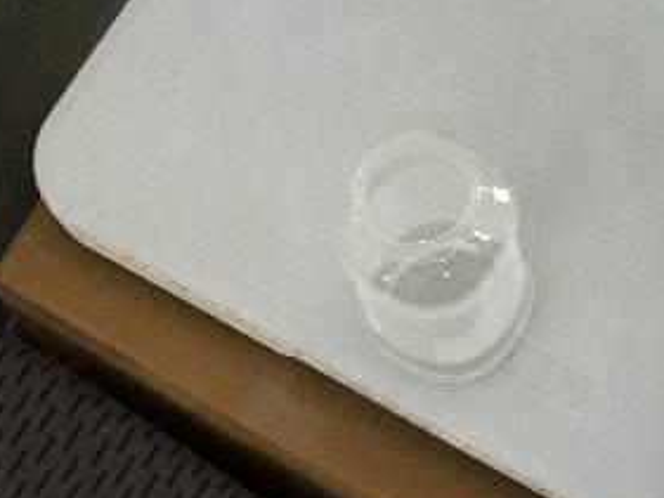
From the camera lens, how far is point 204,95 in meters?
1.470

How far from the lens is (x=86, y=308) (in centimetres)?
148.2

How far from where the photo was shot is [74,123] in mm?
1475

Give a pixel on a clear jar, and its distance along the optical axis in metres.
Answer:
[424,256], 1.248 metres

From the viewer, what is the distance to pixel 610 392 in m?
1.380

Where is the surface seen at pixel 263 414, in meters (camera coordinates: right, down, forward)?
(-0.037, 0.089, 1.446)

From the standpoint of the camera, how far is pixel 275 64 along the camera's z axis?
1471mm

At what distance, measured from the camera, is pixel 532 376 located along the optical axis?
138.9 cm

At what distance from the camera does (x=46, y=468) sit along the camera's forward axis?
1462mm

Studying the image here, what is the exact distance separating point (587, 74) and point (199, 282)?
0.773ft

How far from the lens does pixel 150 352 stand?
1.468 metres

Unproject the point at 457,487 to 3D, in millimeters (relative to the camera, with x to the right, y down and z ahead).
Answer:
(66, 126, 1418)
